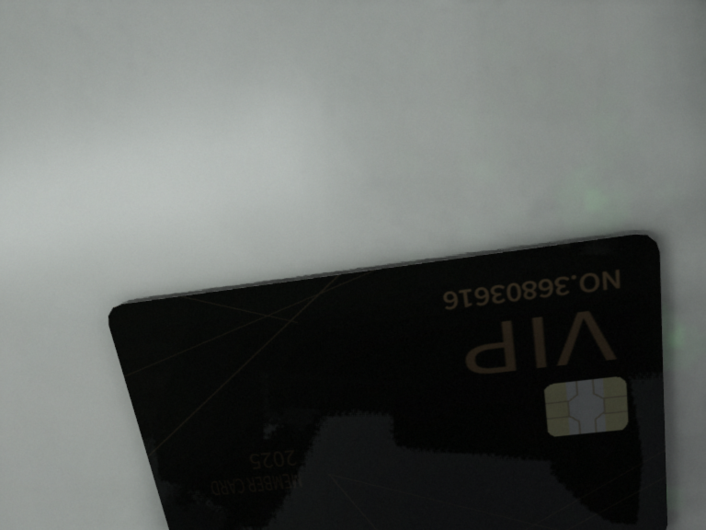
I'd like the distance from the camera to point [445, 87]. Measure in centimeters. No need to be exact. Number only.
9
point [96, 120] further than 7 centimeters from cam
yes
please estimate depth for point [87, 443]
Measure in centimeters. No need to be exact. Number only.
11
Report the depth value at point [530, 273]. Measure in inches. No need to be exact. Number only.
4
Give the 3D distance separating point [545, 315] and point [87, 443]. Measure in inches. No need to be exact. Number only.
3
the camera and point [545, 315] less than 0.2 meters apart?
yes
